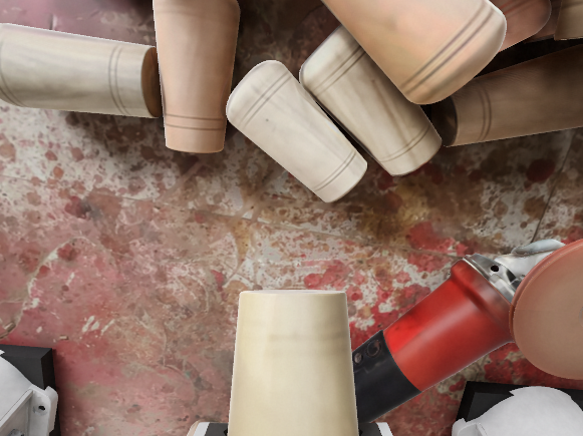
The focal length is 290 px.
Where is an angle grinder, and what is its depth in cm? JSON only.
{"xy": [573, 288], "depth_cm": 21.7}
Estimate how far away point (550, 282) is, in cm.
21.6
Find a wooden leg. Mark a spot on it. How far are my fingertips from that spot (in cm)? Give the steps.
Where the fingertips would meet: at (293, 434), depth ≈ 14.2 cm
Wooden leg: at (209, 47), depth ≈ 22.2 cm
Ahead = object depth - fingertip depth = 22.2 - 14.2 = 8.0 cm
Right of the fingertips ≈ -6.4 cm
Down from the fingertips ≈ -23.0 cm
Distance = sqrt(ahead^2 + right^2 + down^2) = sqrt(8.0^2 + (-6.4)^2 + (-23.0)^2) = 25.2 cm
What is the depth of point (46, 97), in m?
0.233
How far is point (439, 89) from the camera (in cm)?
17.9
